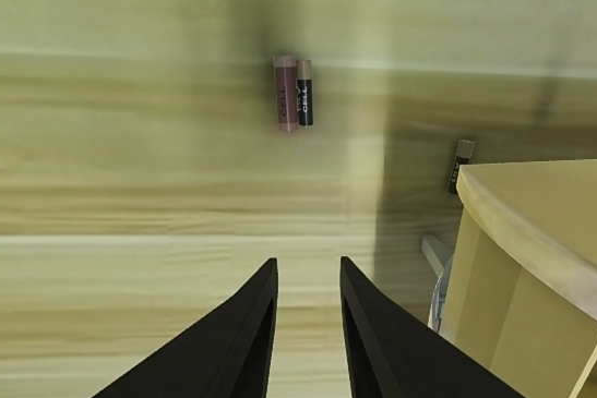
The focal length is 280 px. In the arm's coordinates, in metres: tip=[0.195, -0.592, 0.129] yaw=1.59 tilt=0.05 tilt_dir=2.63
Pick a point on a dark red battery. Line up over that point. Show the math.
Dark red battery: pixel (287, 111)
Where the gripper would land: (306, 169)
Error right in the image ≈ -0.012 m
Error up in the image ≈ 0.047 m
Image right, in the arm's axes = (cos(yaw), sin(yaw)) = (cos(1.59), sin(1.59)) = (-0.019, 1.000)
Image up, in the arm's axes = (-sin(yaw), cos(yaw)) = (-1.000, -0.019)
Move = error right × image right + error up × image up = -0.012 × (-0.019, 1.000) + 0.047 × (-1.000, -0.019) = (-0.047, -0.013) m
Goal = tip + move = (0.195, -0.592) + (-0.047, -0.013) = (0.148, -0.605) m
Distance to move = √((-0.047)² + (-0.013)²) = 0.049 m
Already lined up (within 0.02 m)? 0.049 ≥ 0.02, so no
